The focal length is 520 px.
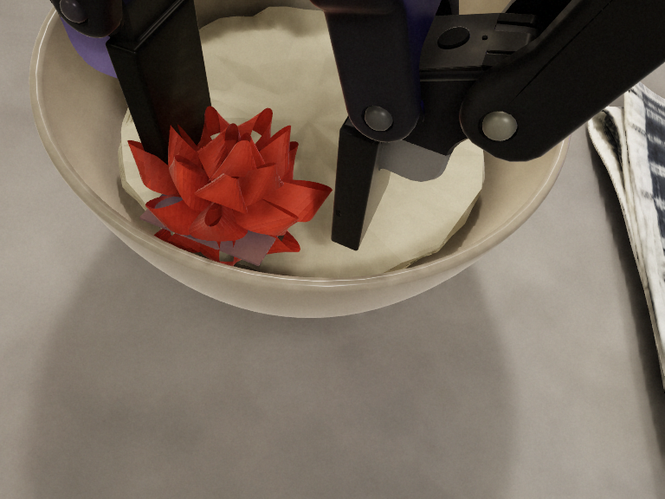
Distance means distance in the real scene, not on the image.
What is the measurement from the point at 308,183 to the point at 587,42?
0.271 feet

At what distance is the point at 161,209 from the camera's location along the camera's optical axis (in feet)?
0.385

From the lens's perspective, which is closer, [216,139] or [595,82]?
[595,82]

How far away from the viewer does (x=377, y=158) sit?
0.097m

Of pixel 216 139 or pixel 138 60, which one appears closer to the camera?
pixel 138 60

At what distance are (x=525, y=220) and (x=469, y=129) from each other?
0.059 m

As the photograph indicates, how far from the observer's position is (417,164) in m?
0.095

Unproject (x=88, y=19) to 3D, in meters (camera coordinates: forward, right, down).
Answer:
(0.092, -0.043, -0.040)

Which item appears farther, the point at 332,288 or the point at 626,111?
the point at 626,111

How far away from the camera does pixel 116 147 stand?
17.3 cm

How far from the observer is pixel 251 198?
0.120 m

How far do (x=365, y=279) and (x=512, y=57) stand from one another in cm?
5.8

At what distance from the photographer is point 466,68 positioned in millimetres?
77

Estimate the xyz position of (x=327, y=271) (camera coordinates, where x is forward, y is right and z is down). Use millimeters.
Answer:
(148, -1, 6)

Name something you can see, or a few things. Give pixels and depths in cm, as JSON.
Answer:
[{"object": "red gift bow", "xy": [244, 222], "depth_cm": 12.1}]

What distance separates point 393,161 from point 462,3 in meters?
0.123

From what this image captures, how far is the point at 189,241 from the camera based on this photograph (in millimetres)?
130

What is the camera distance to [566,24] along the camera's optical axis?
0.061 meters
